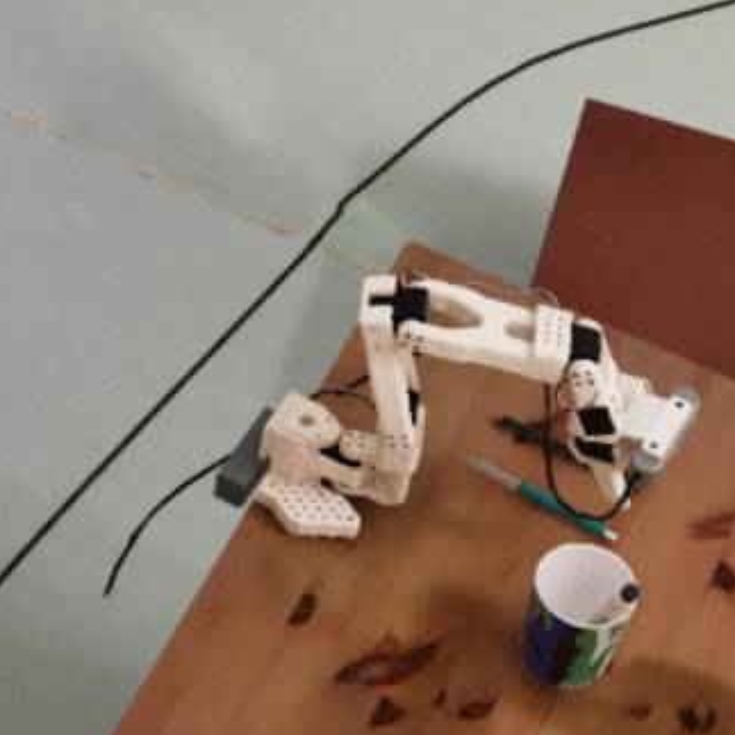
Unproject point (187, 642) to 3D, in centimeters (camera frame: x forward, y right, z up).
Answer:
(249.3, -14.1, -21.6)

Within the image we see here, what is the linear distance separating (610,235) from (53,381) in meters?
0.66

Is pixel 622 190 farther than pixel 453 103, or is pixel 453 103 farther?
pixel 453 103

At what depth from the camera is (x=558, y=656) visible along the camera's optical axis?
2.47 metres

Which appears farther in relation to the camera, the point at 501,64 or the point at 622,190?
the point at 501,64

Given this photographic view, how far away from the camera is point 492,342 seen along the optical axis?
241.7 centimetres

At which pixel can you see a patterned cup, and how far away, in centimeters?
[558,649], 246.4 centimeters

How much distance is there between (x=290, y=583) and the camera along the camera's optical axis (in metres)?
2.55

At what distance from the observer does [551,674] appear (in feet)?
8.17

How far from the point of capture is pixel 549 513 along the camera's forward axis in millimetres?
2634

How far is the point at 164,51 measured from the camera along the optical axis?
156.88 inches

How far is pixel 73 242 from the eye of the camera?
3751 millimetres

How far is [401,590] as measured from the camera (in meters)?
2.56

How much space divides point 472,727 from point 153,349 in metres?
1.26

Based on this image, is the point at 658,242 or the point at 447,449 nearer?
the point at 447,449

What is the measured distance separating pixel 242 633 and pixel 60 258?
1297 mm

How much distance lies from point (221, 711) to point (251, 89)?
1628mm

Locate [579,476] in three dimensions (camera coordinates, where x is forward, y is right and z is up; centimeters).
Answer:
(266.4, 17.8, -9.2)
